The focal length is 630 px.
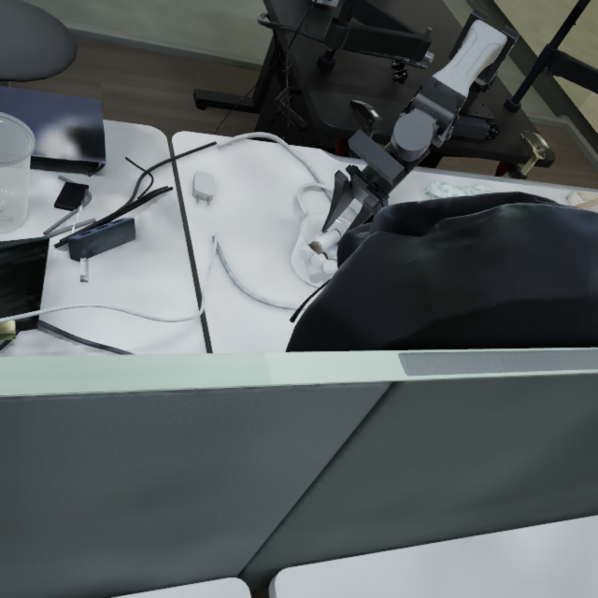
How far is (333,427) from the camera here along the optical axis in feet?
1.538

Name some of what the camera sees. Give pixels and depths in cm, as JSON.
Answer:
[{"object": "white plug", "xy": [206, 192], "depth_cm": 107.3}, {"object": "small dark hub", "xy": [100, 244], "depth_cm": 92.5}, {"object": "white cable", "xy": [272, 136], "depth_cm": 126.0}]

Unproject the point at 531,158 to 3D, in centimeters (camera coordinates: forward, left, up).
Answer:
(158.1, -58.6, 35.5)

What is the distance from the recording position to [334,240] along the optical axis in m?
1.040

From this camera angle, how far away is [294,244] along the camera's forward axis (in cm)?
109.3

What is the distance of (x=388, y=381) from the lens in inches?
17.14

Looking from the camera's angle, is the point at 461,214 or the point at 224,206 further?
the point at 224,206

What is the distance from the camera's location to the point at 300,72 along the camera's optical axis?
4.718 ft

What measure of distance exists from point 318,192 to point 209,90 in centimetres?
159.6

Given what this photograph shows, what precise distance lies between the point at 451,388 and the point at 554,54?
1.388m

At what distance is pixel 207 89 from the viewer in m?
2.604

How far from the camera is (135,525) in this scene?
52.4 centimetres

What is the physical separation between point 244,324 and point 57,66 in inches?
40.86

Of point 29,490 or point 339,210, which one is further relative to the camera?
point 339,210

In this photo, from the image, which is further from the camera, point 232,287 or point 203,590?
point 232,287

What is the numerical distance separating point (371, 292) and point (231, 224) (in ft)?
1.973

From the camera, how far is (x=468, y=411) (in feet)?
1.676

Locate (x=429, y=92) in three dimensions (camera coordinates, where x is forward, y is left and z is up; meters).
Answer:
(0.982, -0.204, 0.324)
